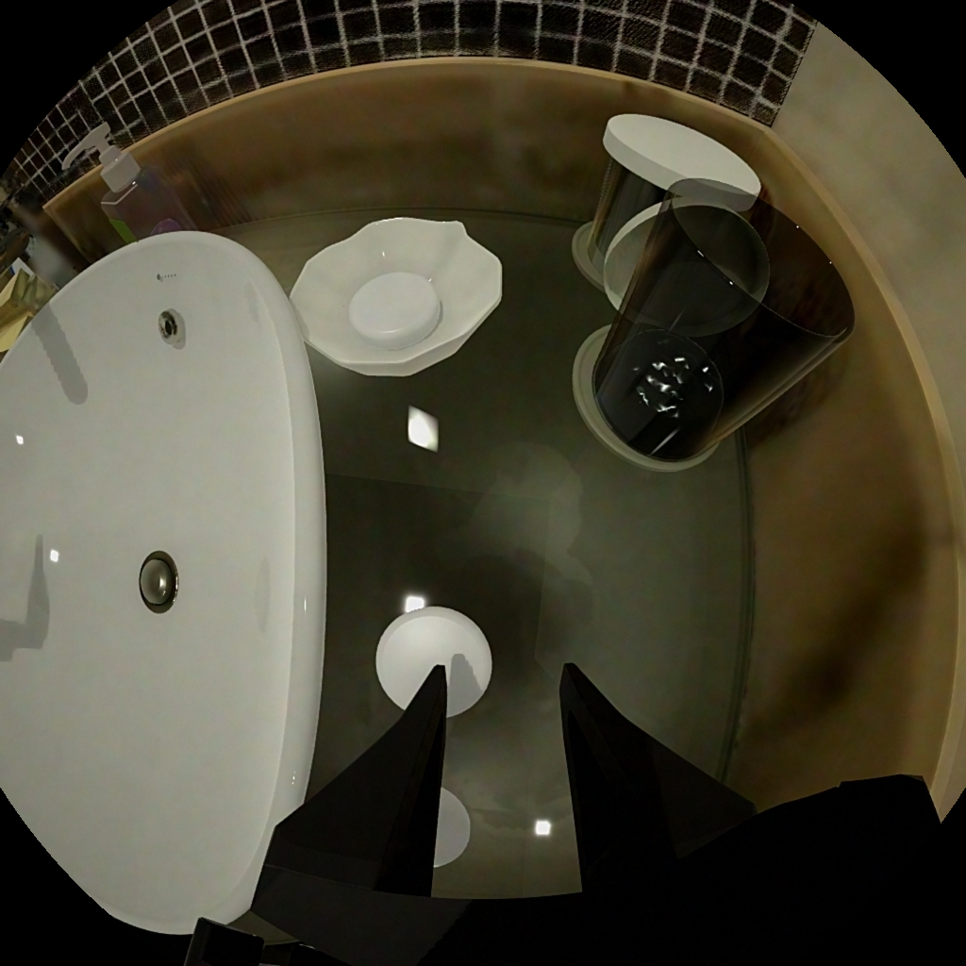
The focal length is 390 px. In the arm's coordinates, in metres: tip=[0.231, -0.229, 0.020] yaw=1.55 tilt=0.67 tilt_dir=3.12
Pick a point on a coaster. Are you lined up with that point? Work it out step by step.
Coaster: at (598, 337)
Spot straight below the gripper: (499, 661)
Gap right in the picture ≈ 0.052 m
Gap up in the picture ≈ 0.149 m
Picture right, in the arm's axes = (cos(yaw), sin(yaw)) = (cos(1.55), sin(1.55)) = (0.021, 1.000)
Picture up, in the arm's axes = (-sin(yaw), cos(yaw)) = (-1.000, 0.021)
Move = gap right × picture right + gap up × picture up = 0.052 × (0.021, 1.000) + 0.149 × (-1.000, 0.021) = (-0.148, 0.055) m
Target = tip + move = (0.231, -0.229) + (-0.148, 0.055) = (0.083, -0.174) m
Distance to move = √((-0.148)² + 0.055²) = 0.158 m
Lined up (within 0.02 m)? 0.158 ≥ 0.02, so no
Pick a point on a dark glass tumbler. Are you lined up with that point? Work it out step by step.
Dark glass tumbler: at (736, 266)
Spot straight below the gripper: (499, 661)
Gap right in the picture ≈ 0.097 m
Gap up in the picture ≈ 0.146 m
Picture right, in the arm's axes = (cos(yaw), sin(yaw)) = (cos(1.55), sin(1.55)) = (0.021, 1.000)
Picture up, in the arm's axes = (-sin(yaw), cos(yaw)) = (-1.000, 0.021)
Move = gap right × picture right + gap up × picture up = 0.097 × (0.021, 1.000) + 0.146 × (-1.000, 0.021) = (-0.144, 0.100) m
Target = tip + move = (0.231, -0.229) + (-0.144, 0.100) = (0.087, -0.129) m
Distance to move = √((-0.144)² + 0.100²) = 0.175 m
Lined up (within 0.02 m)? 0.175 ≥ 0.02, so no
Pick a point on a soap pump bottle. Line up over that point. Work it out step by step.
Soap pump bottle: at (149, 187)
Spot straight below the gripper: (499, 661)
Gap right in the picture ≈ -0.232 m
Gap up in the picture ≈ 0.257 m
Picture right, in the arm's axes = (cos(yaw), sin(yaw)) = (cos(1.55), sin(1.55)) = (0.021, 1.000)
Picture up, in the arm's axes = (-sin(yaw), cos(yaw)) = (-1.000, 0.021)
Move = gap right × picture right + gap up × picture up = -0.232 × (0.021, 1.000) + 0.257 × (-1.000, 0.021) = (-0.262, -0.227) m
Target = tip + move = (0.231, -0.229) + (-0.262, -0.227) = (-0.031, -0.456) m
Distance to move = √((-0.262)² + (-0.227)²) = 0.347 m
Lined up to begin with (within 0.02 m)? 0.347 ≥ 0.02, so no
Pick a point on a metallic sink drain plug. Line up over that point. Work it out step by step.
Metallic sink drain plug: at (156, 570)
Spot straight below the gripper: (499, 661)
Gap right in the picture ≈ -0.267 m
Gap up in the picture ≈ 0.025 m
Picture right, in the arm's axes = (cos(yaw), sin(yaw)) = (cos(1.55), sin(1.55)) = (0.021, 1.000)
Picture up, in the arm's axes = (-sin(yaw), cos(yaw)) = (-1.000, 0.021)
Move = gap right × picture right + gap up × picture up = -0.267 × (0.021, 1.000) + 0.025 × (-1.000, 0.021) = (-0.031, -0.266) m
Target = tip + move = (0.231, -0.229) + (-0.031, -0.266) = (0.200, -0.495) m
Distance to move = √((-0.031)² + (-0.266)²) = 0.268 m
Lined up to begin with (within 0.02 m)? 0.268 ≥ 0.02, so no
